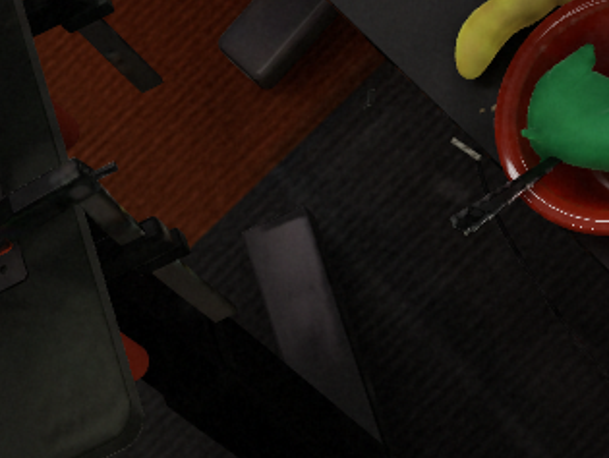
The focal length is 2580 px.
how far away is the yellow banana seen at column 470, row 64 from the camera in this shot 1.72 m
between pixel column 277, row 93 and pixel column 93, row 366 which is further from camera Pixel column 277, row 93
Is it pixel column 441, row 91 or pixel column 188, row 95 that's closer to the camera? Pixel column 441, row 91
Need depth of pixel column 240, row 24 from the camera. 2.67 m
Camera distance of pixel column 343, row 389? 2.48 m
Please report the distance between the lens and pixel column 78, row 91. 2.76 m
